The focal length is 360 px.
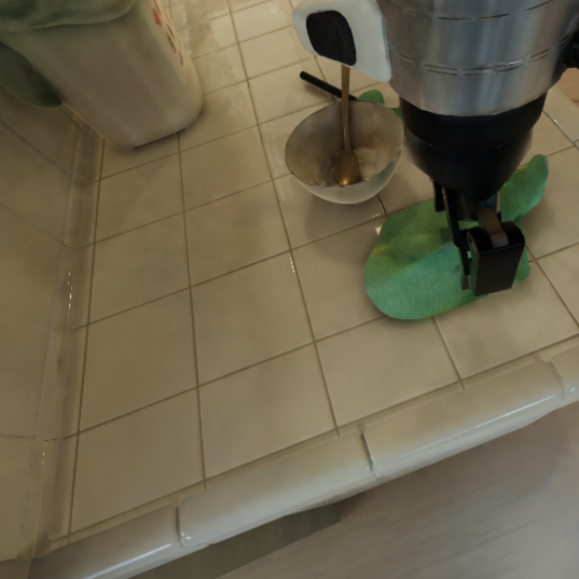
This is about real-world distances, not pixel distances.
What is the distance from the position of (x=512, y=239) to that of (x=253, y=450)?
260 millimetres

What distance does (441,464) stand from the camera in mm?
1004

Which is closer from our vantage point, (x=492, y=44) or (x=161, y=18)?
(x=492, y=44)

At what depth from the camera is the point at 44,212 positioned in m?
0.507

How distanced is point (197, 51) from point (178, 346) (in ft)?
1.753

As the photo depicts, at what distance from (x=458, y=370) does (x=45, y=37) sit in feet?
1.743

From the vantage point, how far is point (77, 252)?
1.692ft

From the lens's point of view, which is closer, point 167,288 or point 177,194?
point 167,288

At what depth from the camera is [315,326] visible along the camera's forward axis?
0.349m

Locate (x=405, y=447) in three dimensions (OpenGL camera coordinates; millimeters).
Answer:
(98, -123, -271)

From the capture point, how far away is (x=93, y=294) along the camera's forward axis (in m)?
0.474

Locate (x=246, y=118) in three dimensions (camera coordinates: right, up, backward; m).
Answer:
(-0.041, 0.244, -0.536)

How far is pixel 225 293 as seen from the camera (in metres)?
0.407

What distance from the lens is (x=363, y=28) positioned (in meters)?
0.145

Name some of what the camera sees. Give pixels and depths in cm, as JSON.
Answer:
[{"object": "spoon", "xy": [343, 168], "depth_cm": 40.2}]

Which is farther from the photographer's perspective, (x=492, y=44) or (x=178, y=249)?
(x=178, y=249)

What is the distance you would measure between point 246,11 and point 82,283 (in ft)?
1.827

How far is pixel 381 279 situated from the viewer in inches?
12.53
